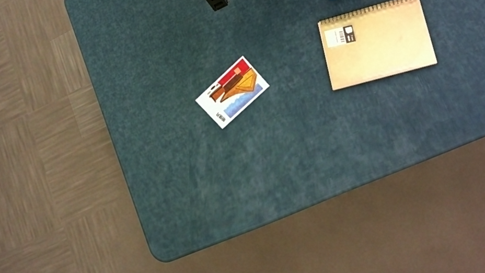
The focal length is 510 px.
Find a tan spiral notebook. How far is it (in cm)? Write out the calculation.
Pixel: (364, 46)
Opposite edges: (325, 55), (427, 28)
Apparent size = √((427 - 325)² + (55 - 28)²) = 106 px
True size ≈ 21.3 cm
Depth = focal length · true size / apparent size = 510 · 21.3 / 106 = 102.5 cm
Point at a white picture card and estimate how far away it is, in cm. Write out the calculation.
Pixel: (236, 86)
Opposite edges: (208, 114), (256, 70)
Apparent size = √((256 - 208)² + (114 - 70)²) = 65 px
True size ≈ 14.5 cm
Depth = focal length · true size / apparent size = 510 · 14.5 / 65 = 113.8 cm
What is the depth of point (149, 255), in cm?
192.7
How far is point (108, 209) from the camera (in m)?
1.993
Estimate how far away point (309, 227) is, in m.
1.788
